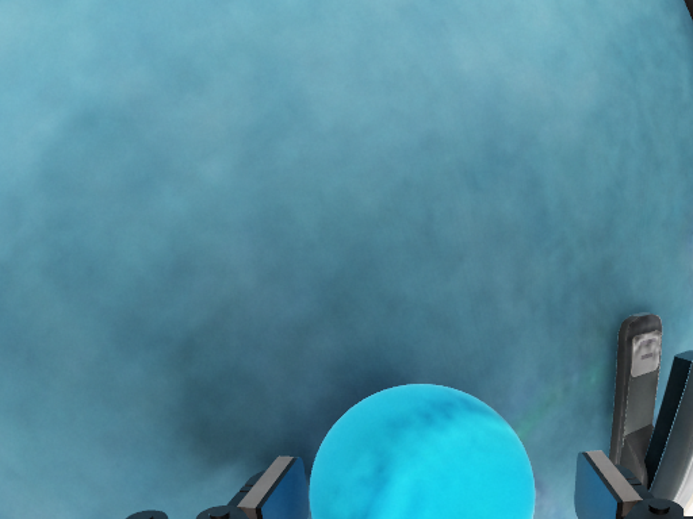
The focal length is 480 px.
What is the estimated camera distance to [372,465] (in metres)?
0.108

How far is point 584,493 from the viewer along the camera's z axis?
0.113m

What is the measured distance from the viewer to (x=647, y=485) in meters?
0.183

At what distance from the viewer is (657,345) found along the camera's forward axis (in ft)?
0.646

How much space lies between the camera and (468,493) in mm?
100
